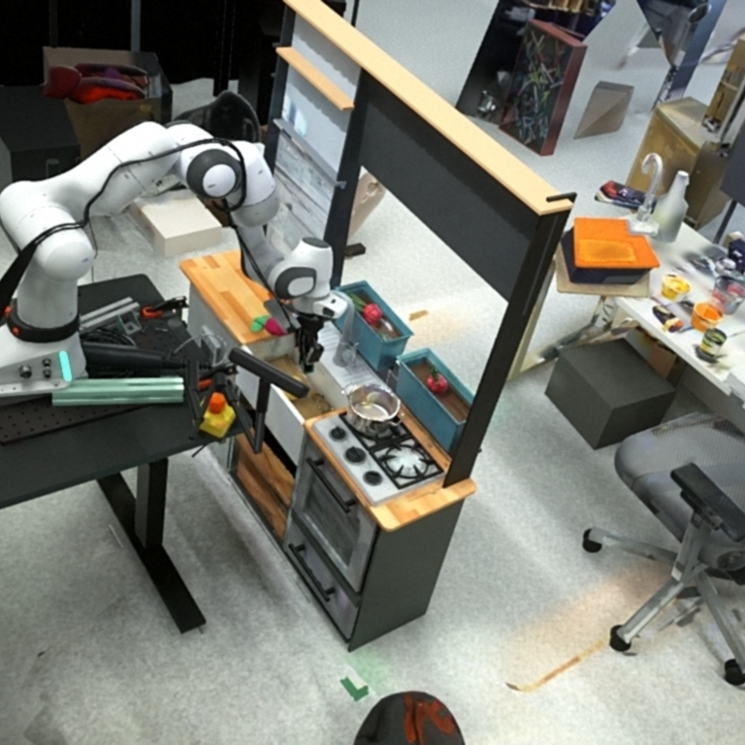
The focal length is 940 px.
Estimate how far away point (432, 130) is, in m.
2.097
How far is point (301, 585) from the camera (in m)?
2.675
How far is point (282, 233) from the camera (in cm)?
271.7
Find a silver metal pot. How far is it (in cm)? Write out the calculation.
Pixel: (378, 414)
Edge pixels: (347, 415), (395, 395)
Span in the image = √((395 - 347)² + (415 - 395)²) = 52 px
Real span ≈ 13.1 cm
Depth = focal length · real span / span in the image = 940 · 13.1 / 52 = 236.8 cm
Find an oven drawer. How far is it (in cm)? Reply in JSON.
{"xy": [321, 587], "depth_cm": 247.5}
